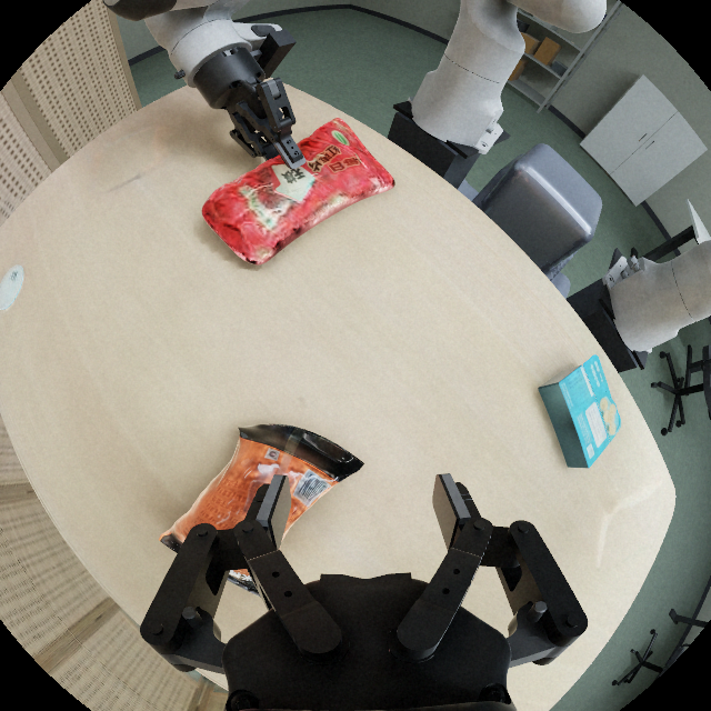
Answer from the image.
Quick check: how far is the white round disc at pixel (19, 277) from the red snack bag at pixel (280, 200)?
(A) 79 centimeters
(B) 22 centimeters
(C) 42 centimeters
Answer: (C)
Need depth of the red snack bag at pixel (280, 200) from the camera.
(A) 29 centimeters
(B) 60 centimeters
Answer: (A)
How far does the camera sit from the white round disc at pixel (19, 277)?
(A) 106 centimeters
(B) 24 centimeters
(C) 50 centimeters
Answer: (B)
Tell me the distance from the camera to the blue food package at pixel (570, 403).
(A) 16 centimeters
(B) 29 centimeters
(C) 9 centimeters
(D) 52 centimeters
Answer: (B)
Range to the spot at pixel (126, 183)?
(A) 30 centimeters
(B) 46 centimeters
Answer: (A)
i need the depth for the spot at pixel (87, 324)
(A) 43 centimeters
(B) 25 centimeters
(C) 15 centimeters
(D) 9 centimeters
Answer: (B)
